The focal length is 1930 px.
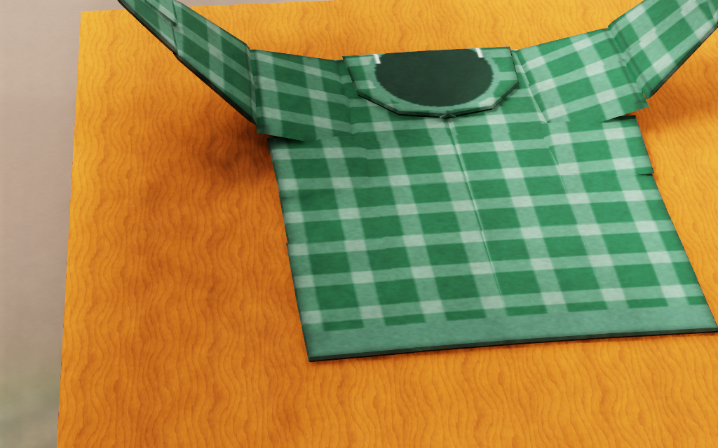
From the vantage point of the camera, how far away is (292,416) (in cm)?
117.6

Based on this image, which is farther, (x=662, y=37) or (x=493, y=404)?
(x=662, y=37)

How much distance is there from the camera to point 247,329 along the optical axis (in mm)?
1253

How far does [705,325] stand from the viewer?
1.25 meters

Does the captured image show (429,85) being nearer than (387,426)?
No

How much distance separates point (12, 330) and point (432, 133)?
346mm

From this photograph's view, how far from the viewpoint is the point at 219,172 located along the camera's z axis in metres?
1.42

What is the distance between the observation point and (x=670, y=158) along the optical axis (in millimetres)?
1437

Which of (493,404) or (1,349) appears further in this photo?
(1,349)

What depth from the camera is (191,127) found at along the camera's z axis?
1478mm

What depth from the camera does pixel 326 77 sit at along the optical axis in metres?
1.52

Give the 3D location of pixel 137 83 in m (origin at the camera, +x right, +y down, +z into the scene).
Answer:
(-0.177, -0.112, 1.537)

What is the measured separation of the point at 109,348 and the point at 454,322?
0.22 meters

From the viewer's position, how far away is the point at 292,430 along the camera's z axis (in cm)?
116.5

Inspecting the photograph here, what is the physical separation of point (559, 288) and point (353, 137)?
240 mm

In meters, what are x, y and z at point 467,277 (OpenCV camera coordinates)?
(0.073, 0.036, 1.295)

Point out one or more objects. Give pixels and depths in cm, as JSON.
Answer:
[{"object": "green plaid garment", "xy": [527, 194], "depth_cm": 138.5}]

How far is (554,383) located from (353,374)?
126mm
